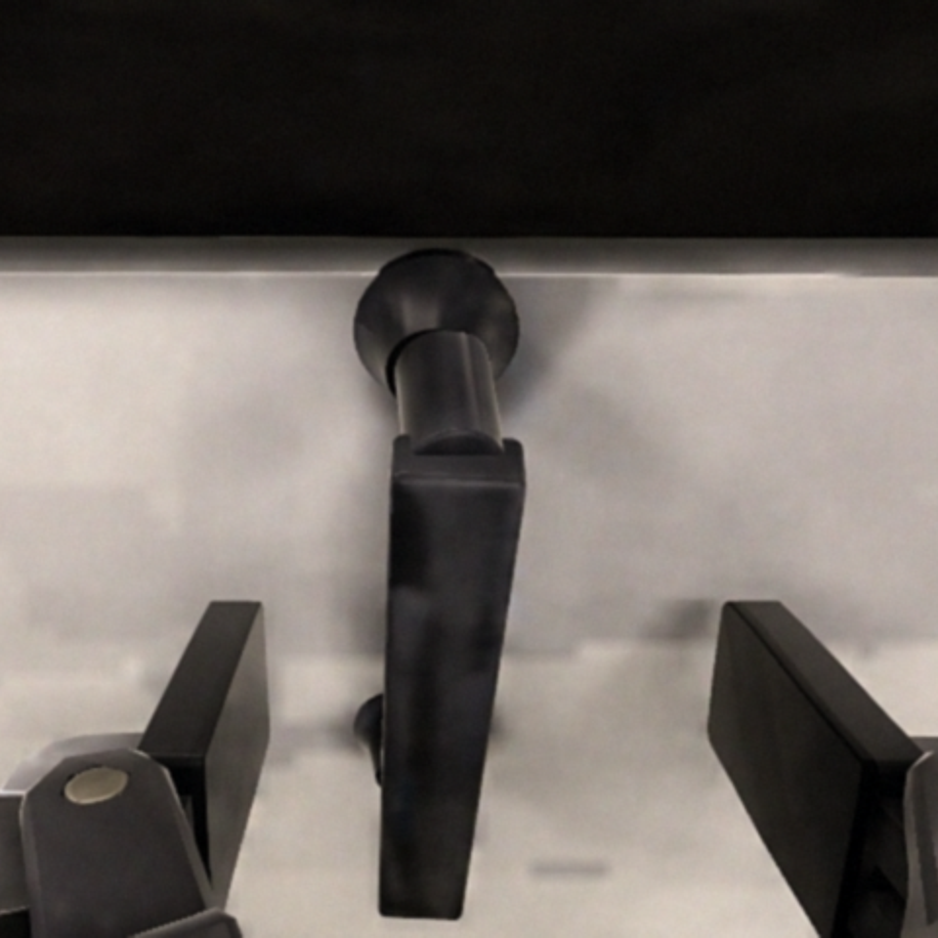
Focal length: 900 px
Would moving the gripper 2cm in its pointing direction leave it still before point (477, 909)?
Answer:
yes
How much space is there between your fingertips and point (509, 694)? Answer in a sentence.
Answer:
The gap from the gripper tips to point (509, 694) is around 2.5cm.
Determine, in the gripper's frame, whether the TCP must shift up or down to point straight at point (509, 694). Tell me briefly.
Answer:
Move down.
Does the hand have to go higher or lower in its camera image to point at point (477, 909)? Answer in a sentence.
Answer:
Judging by the wrist camera, the tool tip reaches alignment with point (477, 909) by moving down.
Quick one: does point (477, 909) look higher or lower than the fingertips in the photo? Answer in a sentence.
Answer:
In the photo, point (477, 909) appears lower than the fingertips.
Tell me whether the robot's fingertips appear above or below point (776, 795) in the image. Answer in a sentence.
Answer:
In the image, the robot's fingertips are above point (776, 795).
